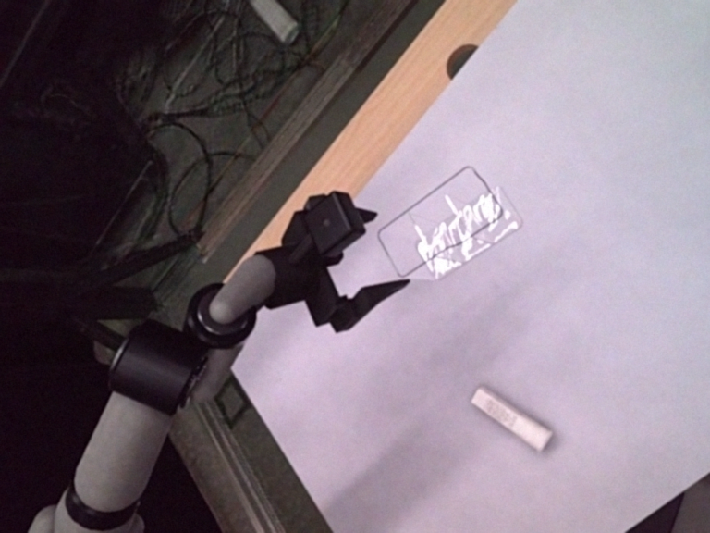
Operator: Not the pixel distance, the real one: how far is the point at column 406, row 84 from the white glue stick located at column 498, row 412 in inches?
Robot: 17.3
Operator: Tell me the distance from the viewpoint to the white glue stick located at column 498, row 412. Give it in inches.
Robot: 24.0
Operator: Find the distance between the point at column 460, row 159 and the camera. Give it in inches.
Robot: 26.5
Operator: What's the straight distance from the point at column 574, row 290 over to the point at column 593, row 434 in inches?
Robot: 6.0
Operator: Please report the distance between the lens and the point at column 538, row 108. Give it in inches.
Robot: 24.8
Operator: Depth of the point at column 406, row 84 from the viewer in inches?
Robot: 29.3
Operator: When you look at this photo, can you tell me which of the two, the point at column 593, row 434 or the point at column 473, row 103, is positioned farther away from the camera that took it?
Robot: point at column 473, row 103
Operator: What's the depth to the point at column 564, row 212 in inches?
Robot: 23.9
